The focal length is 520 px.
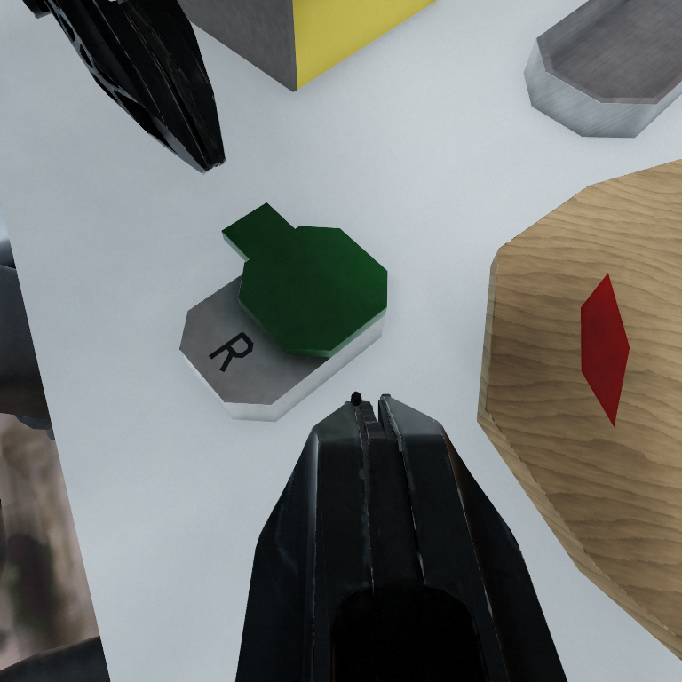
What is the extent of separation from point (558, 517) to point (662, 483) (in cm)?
2.7

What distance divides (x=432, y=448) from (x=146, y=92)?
0.484 ft

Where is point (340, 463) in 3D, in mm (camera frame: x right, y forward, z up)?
(0, 72, -17)

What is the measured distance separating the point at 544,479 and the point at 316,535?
0.08 metres

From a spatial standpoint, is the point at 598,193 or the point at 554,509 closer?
the point at 554,509

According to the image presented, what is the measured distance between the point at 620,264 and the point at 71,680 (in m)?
0.26

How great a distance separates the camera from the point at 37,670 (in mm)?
214

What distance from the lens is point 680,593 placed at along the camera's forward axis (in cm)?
11.3

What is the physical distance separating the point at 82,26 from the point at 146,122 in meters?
0.03

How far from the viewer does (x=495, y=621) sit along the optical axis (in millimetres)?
56

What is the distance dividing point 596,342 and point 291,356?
0.09 meters

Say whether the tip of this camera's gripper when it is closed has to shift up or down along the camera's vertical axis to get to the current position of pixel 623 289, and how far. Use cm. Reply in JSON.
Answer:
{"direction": "up", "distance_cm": 2.8}

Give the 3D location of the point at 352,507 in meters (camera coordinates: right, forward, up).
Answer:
(0.001, 0.064, -0.021)

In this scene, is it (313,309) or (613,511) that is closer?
(613,511)

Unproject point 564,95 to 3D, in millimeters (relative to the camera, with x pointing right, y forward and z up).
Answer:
(98, 229, 108)

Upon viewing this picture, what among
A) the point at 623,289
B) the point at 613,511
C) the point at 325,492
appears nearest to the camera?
the point at 325,492

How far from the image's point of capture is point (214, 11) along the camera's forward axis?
0.24 metres

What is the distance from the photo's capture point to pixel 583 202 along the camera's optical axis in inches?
6.45

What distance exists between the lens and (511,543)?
0.07 meters

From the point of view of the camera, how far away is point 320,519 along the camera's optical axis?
0.206 ft

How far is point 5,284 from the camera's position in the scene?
0.31m

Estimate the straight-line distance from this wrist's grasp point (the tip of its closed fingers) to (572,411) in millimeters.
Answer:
58

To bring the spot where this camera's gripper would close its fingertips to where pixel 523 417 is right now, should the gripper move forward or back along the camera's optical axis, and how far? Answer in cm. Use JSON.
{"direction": "forward", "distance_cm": 2.3}

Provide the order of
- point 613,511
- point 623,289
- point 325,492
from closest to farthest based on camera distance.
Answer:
point 325,492, point 613,511, point 623,289

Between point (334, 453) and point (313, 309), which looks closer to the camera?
point (334, 453)

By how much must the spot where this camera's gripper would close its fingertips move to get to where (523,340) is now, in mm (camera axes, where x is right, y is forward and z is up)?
(44, 33, 14)

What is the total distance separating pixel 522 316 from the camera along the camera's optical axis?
144 millimetres
